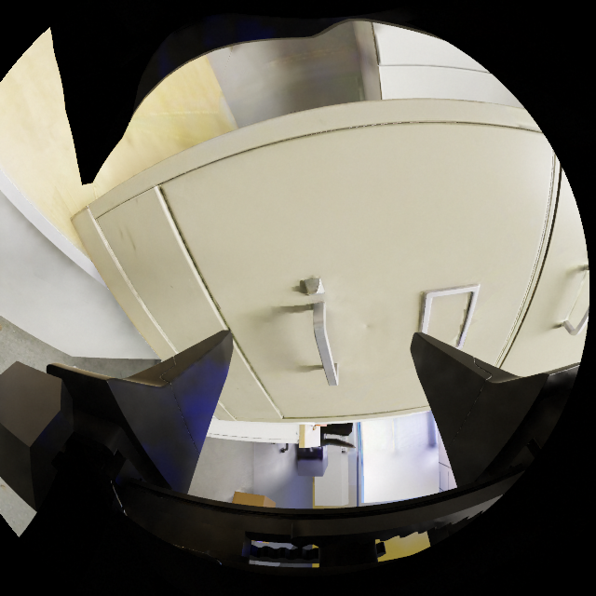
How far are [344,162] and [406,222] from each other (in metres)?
0.059

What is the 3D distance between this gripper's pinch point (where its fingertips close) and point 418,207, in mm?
114

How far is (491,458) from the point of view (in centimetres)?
5.2

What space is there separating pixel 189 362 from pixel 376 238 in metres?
0.146

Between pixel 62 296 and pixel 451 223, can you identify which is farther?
pixel 62 296

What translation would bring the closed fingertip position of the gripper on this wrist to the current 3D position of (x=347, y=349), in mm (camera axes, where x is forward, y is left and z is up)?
(132, -38, -31)

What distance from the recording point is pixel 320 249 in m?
0.181

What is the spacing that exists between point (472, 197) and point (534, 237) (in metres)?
0.080

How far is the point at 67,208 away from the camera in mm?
168

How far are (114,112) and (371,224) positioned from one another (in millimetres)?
171

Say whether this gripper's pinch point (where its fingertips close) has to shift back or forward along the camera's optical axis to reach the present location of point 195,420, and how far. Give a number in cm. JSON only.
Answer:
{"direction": "back", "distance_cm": 3.9}

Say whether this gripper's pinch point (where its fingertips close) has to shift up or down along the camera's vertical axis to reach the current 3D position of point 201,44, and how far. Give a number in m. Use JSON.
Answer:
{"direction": "up", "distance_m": 0.036}

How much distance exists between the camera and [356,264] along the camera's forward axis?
0.185 m

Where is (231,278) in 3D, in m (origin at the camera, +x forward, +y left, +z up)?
(0.206, 0.055, 0.016)

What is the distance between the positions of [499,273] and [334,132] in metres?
0.178

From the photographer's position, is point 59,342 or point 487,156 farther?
point 59,342

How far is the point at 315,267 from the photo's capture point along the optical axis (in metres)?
0.191

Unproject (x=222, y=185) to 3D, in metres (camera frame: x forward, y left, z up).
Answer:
(0.156, 0.052, 0.077)

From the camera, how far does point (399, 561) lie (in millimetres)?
8

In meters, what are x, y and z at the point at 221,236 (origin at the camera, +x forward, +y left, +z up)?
(0.181, 0.058, 0.047)

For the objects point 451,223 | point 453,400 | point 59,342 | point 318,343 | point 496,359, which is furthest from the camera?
point 59,342

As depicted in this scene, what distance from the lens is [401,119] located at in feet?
0.382

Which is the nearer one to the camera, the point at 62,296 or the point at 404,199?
the point at 404,199

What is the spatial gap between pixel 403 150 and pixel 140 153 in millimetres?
342

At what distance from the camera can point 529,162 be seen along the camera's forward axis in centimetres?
11.0

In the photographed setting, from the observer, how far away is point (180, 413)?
6.7 cm

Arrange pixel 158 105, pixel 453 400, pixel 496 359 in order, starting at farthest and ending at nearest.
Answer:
pixel 158 105, pixel 496 359, pixel 453 400
